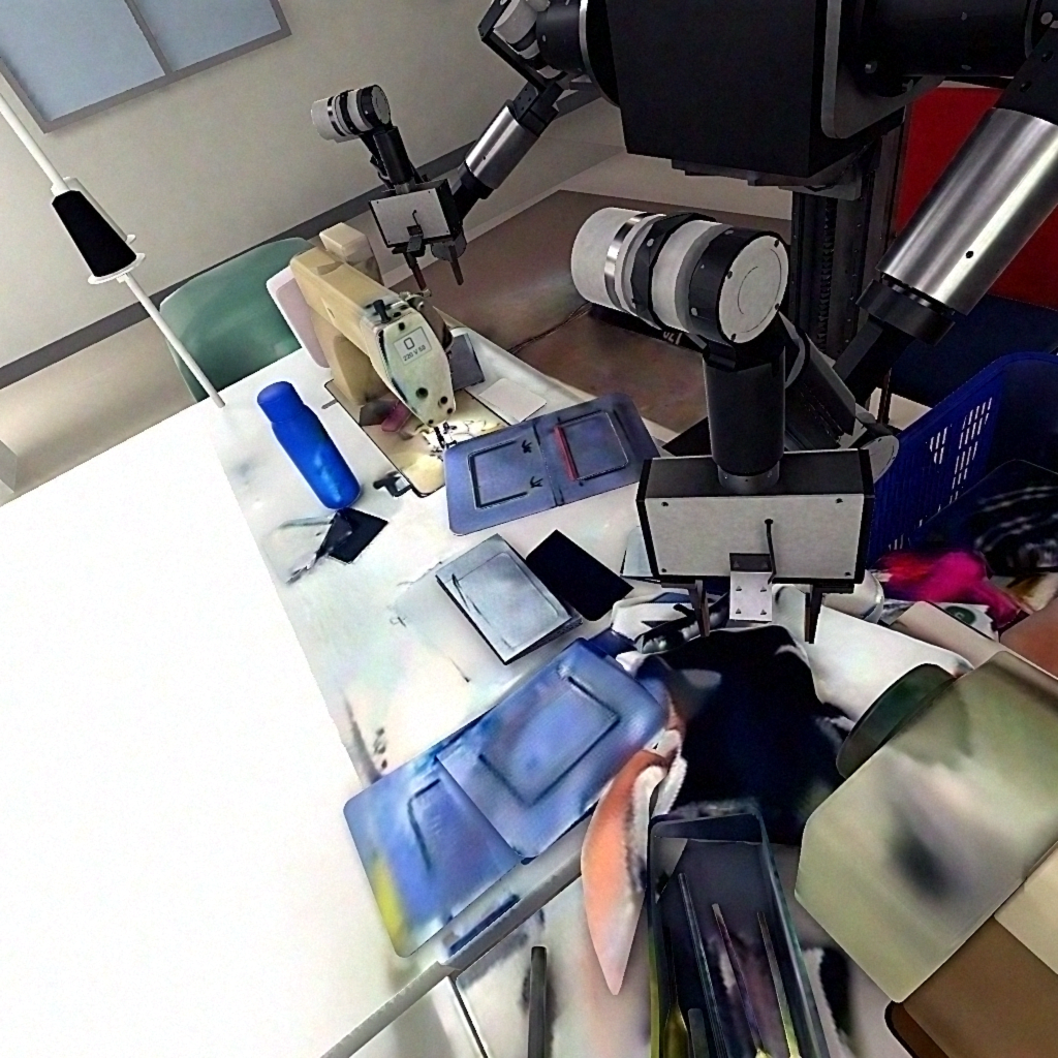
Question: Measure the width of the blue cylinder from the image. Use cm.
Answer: 6.0

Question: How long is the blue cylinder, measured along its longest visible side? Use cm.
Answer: 19.7

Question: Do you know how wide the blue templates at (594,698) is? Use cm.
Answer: 18.3

